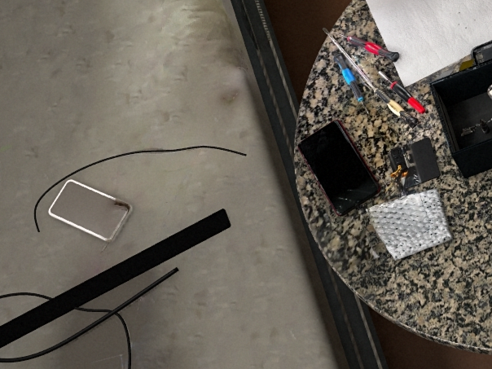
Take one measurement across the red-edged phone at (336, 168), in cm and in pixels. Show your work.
Physical size ≈ 7.9 cm
Endpoints: (316, 181), (360, 154)
Size in the image = √((360 − 316)² + (181 − 154)²) = 52 px
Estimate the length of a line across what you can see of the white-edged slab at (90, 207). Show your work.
Physical size ≈ 7.8 cm
Endpoints: (81, 229), (98, 191)
Size in the image = √((98 − 81)² + (229 − 191)²) = 42 px
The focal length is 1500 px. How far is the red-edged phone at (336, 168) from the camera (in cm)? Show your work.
Depth = focal length × physical size ÷ size in the image = 1500 × 7.9 ÷ 52 = 227.9 cm
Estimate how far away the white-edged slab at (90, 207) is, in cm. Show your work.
Depth = focal length × physical size ÷ size in the image = 1500 × 7.8 ÷ 42 = 278.6 cm
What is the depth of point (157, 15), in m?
2.893
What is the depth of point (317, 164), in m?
2.321
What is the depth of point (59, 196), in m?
2.761
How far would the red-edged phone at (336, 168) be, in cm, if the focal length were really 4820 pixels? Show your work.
Depth = focal length × physical size ÷ size in the image = 4820 × 7.9 ÷ 52 = 732.3 cm
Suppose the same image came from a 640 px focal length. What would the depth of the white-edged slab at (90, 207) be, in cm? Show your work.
Depth = focal length × physical size ÷ size in the image = 640 × 7.8 ÷ 42 = 118.9 cm
